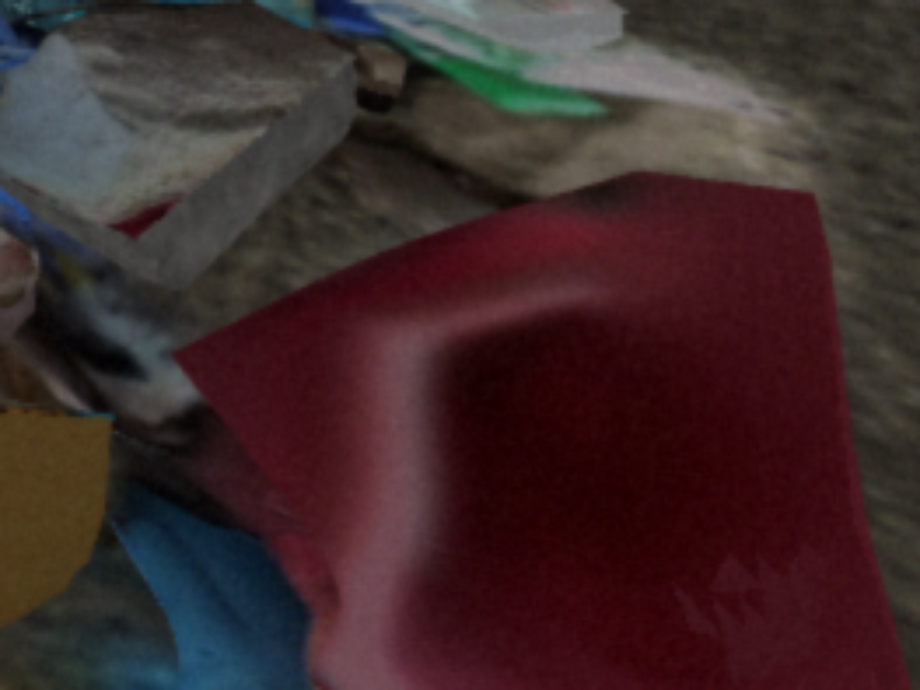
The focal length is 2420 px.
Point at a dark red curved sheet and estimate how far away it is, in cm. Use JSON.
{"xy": [687, 621], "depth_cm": 140.1}
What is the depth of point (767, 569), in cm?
137.8
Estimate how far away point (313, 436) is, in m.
1.509
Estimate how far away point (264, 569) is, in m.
1.429
